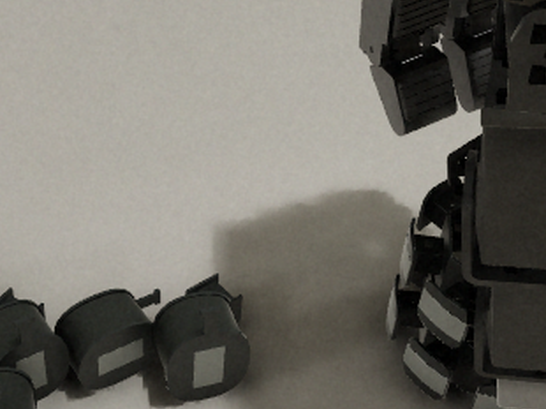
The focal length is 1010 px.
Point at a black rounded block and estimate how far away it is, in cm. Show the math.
Position in the image: (108, 351)
Edges: (97, 292), (137, 371)
Size in pixels = sqrt((137 - 97)^2 + (371 - 292)^2) = 89 px
True size ≈ 3.4 cm
Depth = focal length * true size / size in pixels = 1010 * 3.4 / 89 = 38.6 cm
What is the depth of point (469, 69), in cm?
37.1
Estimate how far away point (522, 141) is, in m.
0.201
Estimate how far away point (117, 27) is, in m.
0.551
